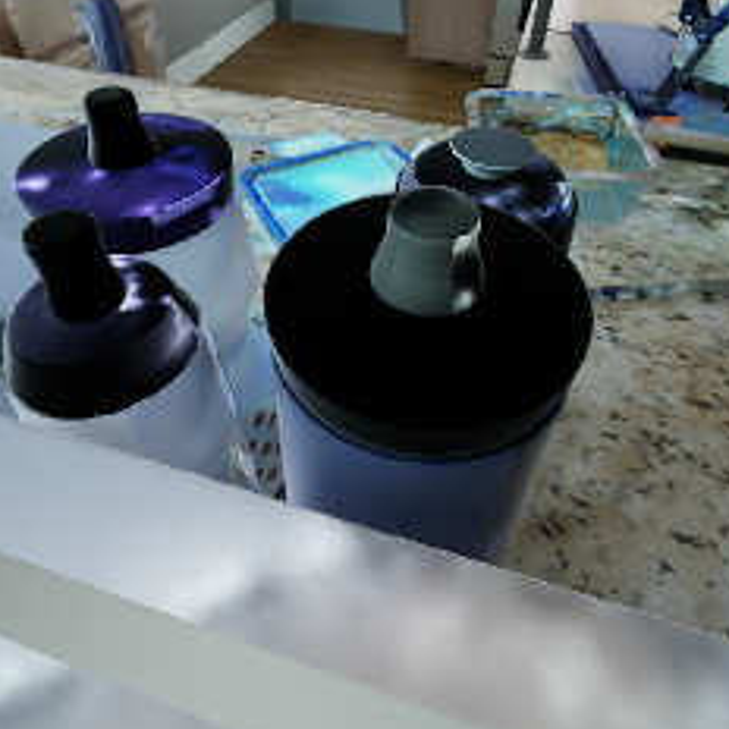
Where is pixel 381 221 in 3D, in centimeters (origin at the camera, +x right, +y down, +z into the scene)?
(0.4, -3.6, 12.7)

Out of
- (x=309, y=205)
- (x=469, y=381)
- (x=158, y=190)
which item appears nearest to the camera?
(x=469, y=381)

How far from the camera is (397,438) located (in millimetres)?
102

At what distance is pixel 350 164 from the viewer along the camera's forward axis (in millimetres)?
555

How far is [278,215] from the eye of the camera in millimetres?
501

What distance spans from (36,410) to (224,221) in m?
0.090

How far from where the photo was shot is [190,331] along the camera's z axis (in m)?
0.150

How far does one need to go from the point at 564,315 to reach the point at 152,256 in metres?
0.135

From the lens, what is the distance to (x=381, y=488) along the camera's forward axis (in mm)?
116

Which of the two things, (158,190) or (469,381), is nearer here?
(469,381)

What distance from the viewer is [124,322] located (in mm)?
137

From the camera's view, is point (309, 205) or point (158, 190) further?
point (309, 205)

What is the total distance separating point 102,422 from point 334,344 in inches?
2.75

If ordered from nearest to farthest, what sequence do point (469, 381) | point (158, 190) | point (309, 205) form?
point (469, 381), point (158, 190), point (309, 205)

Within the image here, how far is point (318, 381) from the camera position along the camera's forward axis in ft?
0.330

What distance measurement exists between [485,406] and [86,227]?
0.095 metres

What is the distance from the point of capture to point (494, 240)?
124 millimetres

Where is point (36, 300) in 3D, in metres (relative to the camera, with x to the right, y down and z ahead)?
(-0.083, -0.020, 0.141)

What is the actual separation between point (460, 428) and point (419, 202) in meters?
0.042

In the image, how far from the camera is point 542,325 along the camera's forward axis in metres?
0.108

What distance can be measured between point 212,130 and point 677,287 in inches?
15.56

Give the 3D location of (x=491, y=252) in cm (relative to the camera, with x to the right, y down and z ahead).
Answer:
(2.8, -2.7, 12.1)
